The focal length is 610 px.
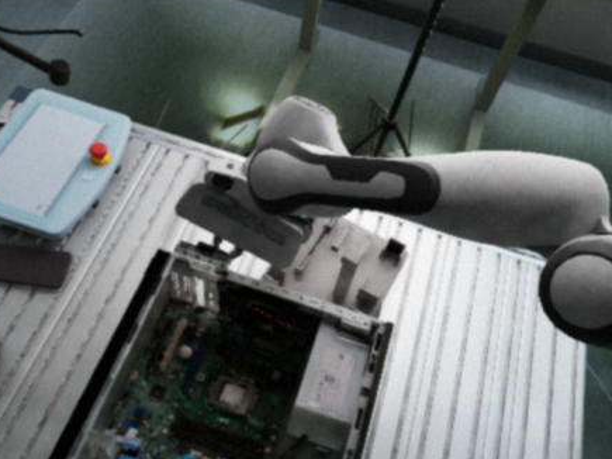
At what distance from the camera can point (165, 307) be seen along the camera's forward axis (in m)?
1.014

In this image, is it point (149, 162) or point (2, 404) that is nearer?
point (2, 404)

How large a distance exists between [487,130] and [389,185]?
6.646 feet

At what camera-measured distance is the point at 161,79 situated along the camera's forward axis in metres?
2.490

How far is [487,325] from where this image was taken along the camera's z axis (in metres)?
1.100

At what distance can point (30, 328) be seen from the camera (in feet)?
3.235

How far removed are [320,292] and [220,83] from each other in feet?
5.408

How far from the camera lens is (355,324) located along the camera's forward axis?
2.842 feet

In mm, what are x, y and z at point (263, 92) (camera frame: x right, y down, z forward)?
(-173, -564, 2522)

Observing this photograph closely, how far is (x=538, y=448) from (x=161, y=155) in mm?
858

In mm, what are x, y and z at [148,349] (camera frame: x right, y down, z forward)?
(-250, 191, 972)

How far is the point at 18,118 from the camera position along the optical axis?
3.777 feet

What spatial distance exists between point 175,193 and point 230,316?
297 millimetres

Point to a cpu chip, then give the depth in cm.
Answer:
(235,394), 94.3 cm

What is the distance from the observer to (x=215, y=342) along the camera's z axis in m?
0.990

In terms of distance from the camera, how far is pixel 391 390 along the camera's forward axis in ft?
3.283

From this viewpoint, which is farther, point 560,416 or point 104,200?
point 104,200

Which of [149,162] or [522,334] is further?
[149,162]

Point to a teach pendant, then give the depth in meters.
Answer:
(54, 135), 1.140 meters
